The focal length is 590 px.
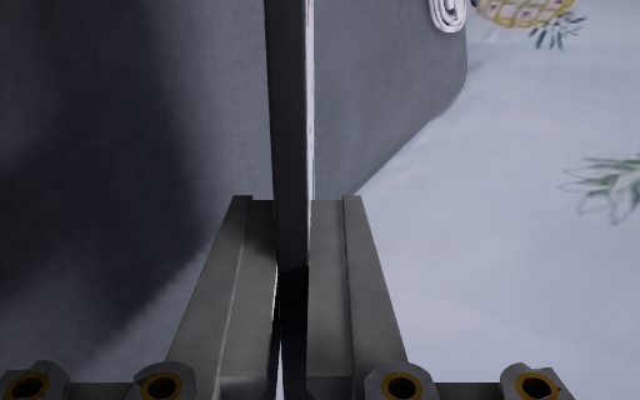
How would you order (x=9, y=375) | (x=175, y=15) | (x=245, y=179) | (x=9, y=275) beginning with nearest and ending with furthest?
(x=9, y=375), (x=9, y=275), (x=175, y=15), (x=245, y=179)

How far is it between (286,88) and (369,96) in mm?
349

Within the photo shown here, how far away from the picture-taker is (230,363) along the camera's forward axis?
0.096 metres

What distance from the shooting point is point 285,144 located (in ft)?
0.345

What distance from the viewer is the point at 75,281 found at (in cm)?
27.4

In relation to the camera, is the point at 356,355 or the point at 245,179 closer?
the point at 356,355

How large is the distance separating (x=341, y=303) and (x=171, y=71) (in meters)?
0.218

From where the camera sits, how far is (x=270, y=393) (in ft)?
0.368

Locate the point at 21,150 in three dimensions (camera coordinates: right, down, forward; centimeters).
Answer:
(-12.3, -2.0, 24.2)

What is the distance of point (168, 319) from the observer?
12.73 inches

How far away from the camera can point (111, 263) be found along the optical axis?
0.287m

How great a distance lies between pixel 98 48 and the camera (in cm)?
26.1

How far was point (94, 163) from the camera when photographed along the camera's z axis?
0.270 metres

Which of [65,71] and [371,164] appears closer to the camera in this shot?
[65,71]

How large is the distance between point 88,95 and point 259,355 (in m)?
0.201

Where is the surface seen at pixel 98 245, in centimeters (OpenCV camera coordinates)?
(-10.5, 2.2, 27.9)

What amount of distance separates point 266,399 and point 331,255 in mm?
31

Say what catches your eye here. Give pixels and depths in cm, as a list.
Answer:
- white coiled cable (460, 15): 51.5 cm
